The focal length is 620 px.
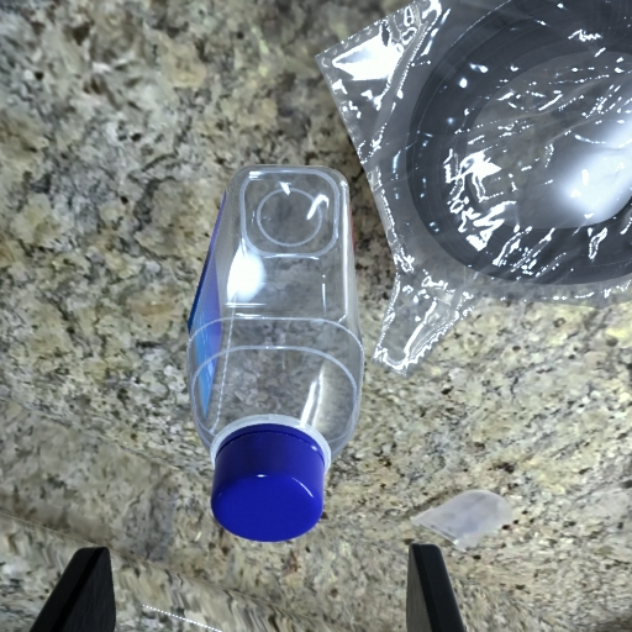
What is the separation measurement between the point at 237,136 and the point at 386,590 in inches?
13.59

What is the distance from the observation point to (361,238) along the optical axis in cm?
32.0

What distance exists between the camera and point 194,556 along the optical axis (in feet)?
1.271

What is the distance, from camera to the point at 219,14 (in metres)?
0.257

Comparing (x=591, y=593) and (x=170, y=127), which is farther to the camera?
(x=591, y=593)

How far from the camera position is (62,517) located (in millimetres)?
357

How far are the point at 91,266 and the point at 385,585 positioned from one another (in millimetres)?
313

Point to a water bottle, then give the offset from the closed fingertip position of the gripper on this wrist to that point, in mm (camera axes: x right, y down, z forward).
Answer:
[290, 300], offset (4, -60, 62)

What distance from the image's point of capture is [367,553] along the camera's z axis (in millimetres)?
472

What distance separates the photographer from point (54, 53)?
26.7 cm

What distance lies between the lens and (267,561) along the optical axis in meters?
0.415

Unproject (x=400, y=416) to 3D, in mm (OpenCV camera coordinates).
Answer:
(54, 65, 397)

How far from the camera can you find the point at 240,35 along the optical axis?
0.262 m

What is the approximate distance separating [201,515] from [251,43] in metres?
0.294

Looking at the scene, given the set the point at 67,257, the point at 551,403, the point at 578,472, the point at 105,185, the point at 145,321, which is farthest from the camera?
the point at 578,472

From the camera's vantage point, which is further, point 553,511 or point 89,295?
point 553,511

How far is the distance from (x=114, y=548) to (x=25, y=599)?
5.8cm

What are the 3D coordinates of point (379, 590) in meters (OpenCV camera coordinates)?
(0.047, 0.202, 0.453)
